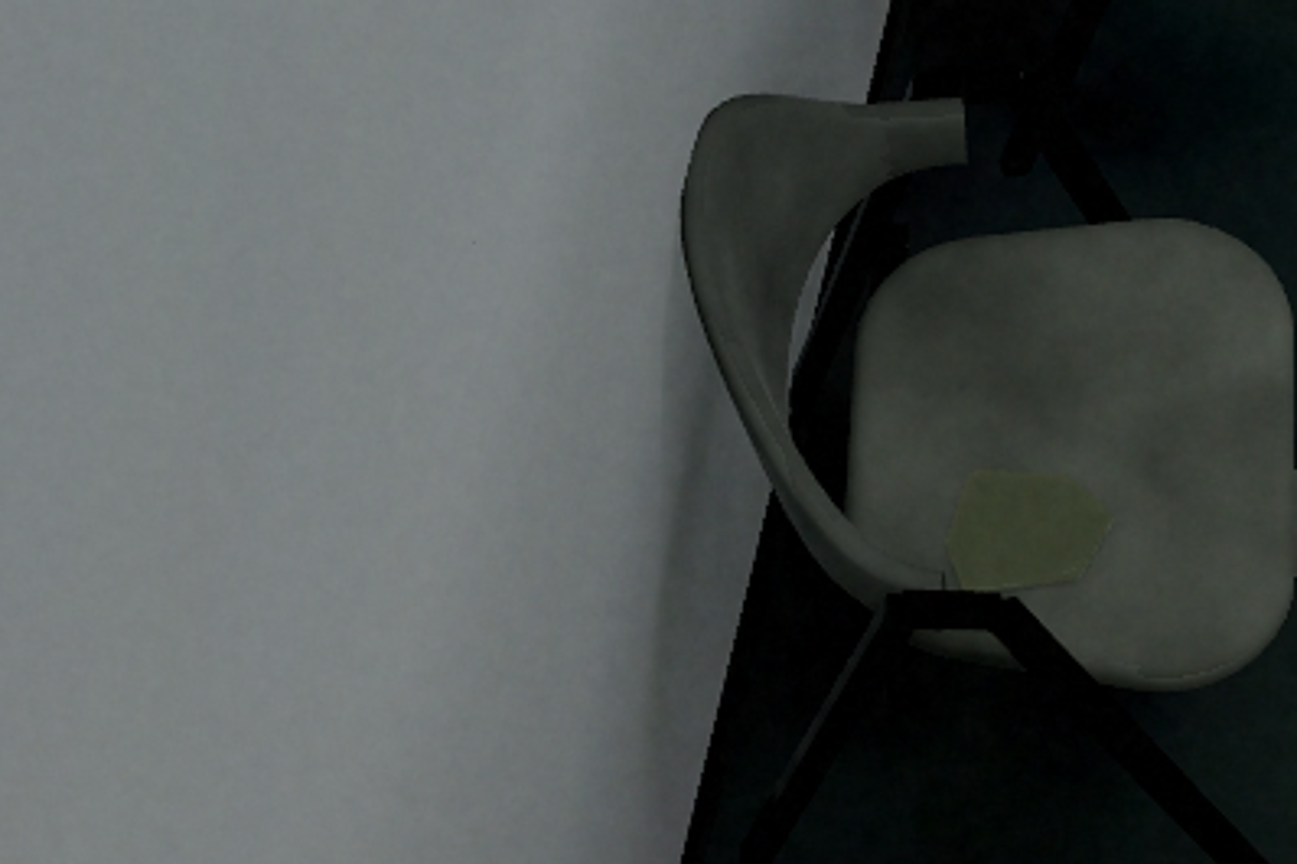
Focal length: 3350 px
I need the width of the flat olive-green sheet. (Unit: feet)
0.4 feet
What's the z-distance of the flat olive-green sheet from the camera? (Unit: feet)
9.0 feet
